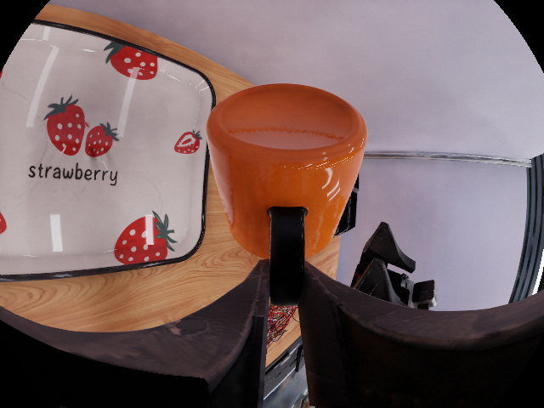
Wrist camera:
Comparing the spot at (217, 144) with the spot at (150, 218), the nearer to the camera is the spot at (217, 144).
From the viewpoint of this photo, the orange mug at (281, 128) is 8.7 cm away.
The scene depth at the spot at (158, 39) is 19.4 cm.
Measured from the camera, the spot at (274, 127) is 8.8 cm away.
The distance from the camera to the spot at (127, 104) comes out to 18.3 cm.
